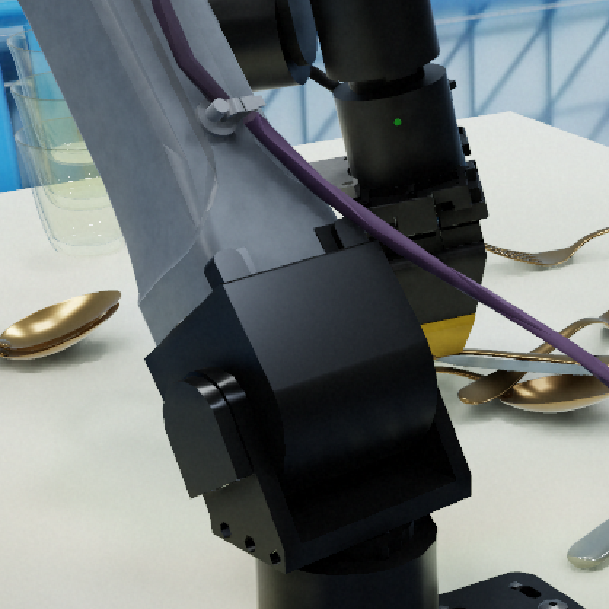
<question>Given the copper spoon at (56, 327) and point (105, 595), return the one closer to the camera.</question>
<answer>point (105, 595)</answer>
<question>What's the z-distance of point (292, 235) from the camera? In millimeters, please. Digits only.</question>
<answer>622</answer>
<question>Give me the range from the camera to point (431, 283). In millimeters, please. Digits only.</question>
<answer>906</answer>
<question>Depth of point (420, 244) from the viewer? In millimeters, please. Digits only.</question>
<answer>904</answer>
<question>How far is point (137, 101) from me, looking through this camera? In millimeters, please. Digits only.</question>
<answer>624</answer>
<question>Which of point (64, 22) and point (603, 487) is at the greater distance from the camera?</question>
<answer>point (603, 487)</answer>
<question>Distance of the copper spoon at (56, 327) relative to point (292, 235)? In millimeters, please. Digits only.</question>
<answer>441</answer>
